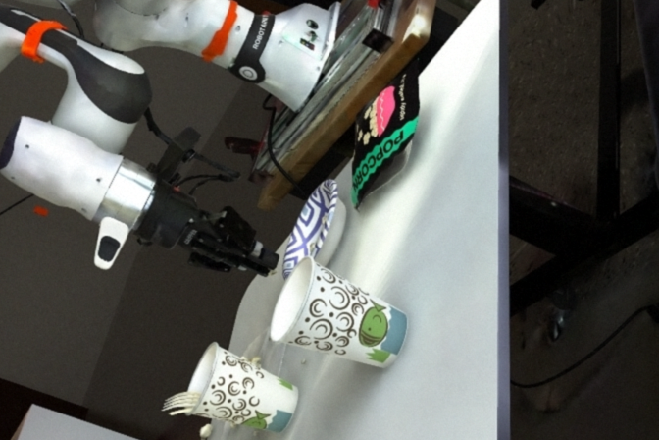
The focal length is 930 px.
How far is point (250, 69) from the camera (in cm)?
160.7
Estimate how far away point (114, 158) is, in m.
1.122
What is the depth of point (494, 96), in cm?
95.3
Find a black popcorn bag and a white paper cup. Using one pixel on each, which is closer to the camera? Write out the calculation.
Black popcorn bag: at (387, 146), depth ≈ 107.8 cm
White paper cup: at (351, 312), depth ≈ 87.5 cm
Comparison: 87.5 < 107.8
Closer to the camera: white paper cup
